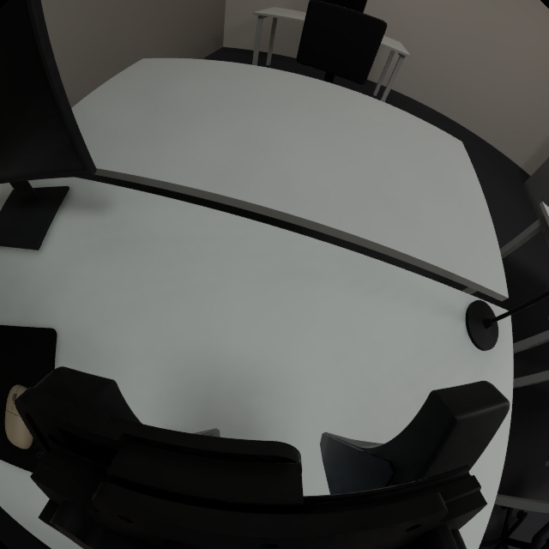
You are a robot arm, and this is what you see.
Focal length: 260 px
Query: Which is nearer in depth, point (352, 41) or point (240, 245)?
Result: point (240, 245)
Query: Which is nearer in depth, point (492, 360) or point (158, 382)?
Result: point (158, 382)
Query: Which is nearer in depth, point (500, 266) or point (131, 320)?
Result: point (131, 320)
Query: how far away is point (240, 245) from point (131, 320)
Use inches.
Result: 8.2
Query: Camera-to-point (461, 176) range (inches)?
Result: 25.6
Query: If I drew a straight line from point (461, 176) to point (352, 41), how long would it be (inches)?
Result: 39.7
Query: Point (158, 382) from point (492, 360), distance (inches)?
Result: 24.4
